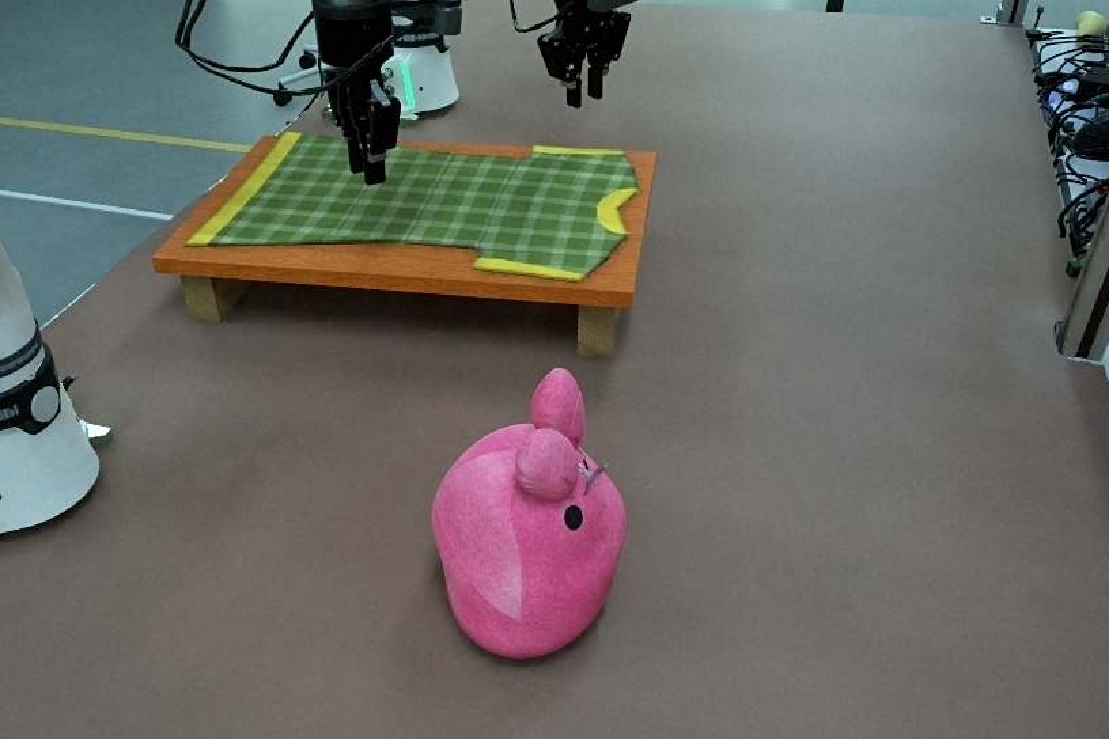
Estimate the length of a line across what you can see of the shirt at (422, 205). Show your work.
Actual size ≈ 49.2 cm
Edge pixels: (231, 195), (620, 217)
Apparent size = sqrt((620 - 231)^2 + (217 - 195)^2) = 390 px
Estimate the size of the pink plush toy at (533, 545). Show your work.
Actual size ≈ 17.6 cm
Edge pixels: (490, 433), (570, 641)
Apparent size = sqrt((570 - 490)^2 + (641 - 433)^2) = 223 px
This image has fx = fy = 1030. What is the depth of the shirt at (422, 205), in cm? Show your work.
Depth = focal length * actual size / apparent size = 1030 * 49.2 / 390 = 129.9 cm
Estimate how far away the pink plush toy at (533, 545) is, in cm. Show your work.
Depth = focal length * actual size / apparent size = 1030 * 17.6 / 223 = 81.3 cm
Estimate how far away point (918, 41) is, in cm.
193.5
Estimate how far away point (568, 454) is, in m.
0.767
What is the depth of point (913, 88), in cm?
175.1
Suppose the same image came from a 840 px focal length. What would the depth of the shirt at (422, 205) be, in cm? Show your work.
Depth = focal length * actual size / apparent size = 840 * 49.2 / 390 = 106.0 cm
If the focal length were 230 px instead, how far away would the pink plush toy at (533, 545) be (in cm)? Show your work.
Depth = focal length * actual size / apparent size = 230 * 17.6 / 223 = 18.2 cm
